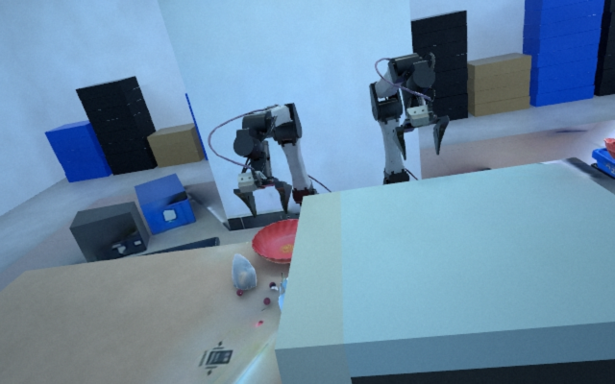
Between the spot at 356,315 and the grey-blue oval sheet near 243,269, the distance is 61 centimetres.
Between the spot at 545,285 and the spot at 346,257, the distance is 32 centimetres.
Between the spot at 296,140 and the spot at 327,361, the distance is 84 centimetres.
